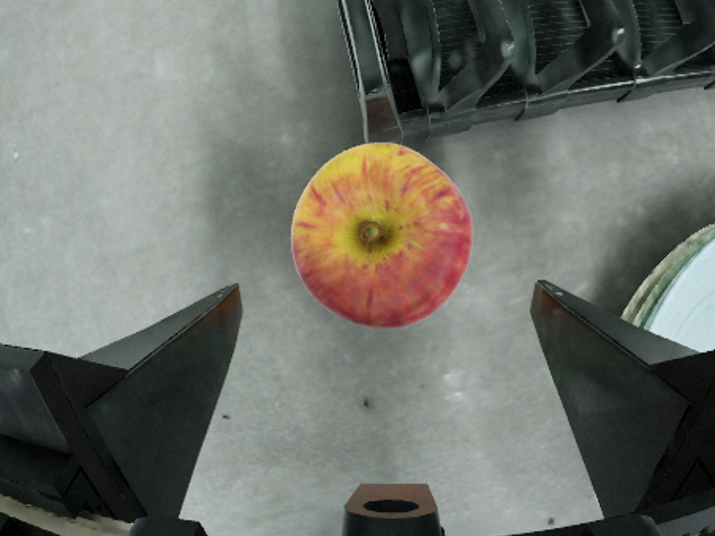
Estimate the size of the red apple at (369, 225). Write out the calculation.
Physical size ≈ 6.3 cm
Edges: (316, 172), (446, 301)
Apparent size = √((446 − 316)² + (301 − 172)²) = 183 px
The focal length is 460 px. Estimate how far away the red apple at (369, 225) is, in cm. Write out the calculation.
Depth = focal length × physical size ÷ apparent size = 460 × 6.3 ÷ 183 = 15.8 cm
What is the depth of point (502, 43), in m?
0.148
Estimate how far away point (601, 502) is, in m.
0.087
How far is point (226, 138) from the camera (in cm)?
21.9
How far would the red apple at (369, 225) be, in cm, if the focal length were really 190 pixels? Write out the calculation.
Depth = focal length × physical size ÷ apparent size = 190 × 6.3 ÷ 183 = 6.5 cm
